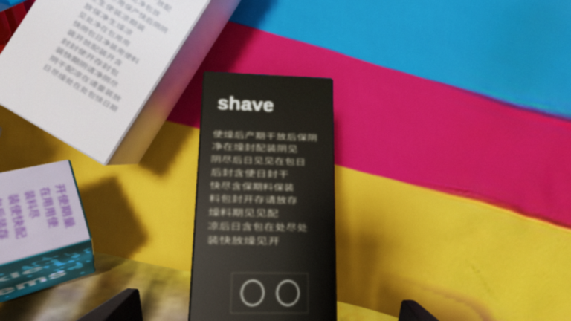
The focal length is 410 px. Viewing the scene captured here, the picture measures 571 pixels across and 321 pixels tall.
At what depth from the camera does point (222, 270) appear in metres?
0.109

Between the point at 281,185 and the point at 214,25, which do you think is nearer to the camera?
the point at 281,185

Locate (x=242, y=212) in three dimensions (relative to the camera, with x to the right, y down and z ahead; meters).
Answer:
(-0.012, 0.014, 0.113)

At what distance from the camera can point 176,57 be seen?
124 mm

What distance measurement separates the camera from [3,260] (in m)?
0.109

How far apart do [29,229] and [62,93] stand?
0.129 ft

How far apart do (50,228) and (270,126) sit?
0.068 metres

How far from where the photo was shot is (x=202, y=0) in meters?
0.122

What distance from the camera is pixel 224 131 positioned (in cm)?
11.8

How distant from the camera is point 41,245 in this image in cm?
11.4

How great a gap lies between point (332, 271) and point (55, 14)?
106mm

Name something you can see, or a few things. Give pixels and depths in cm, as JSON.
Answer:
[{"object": "black box", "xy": [235, 276], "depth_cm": 10.9}]

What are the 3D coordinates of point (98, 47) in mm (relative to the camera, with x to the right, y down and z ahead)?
(-54, -33, 119)

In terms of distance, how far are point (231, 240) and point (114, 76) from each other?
0.191 feet

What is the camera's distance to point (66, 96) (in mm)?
118

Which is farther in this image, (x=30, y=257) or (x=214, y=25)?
(x=214, y=25)

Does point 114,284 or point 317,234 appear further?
point 114,284

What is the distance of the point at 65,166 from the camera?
0.128 metres
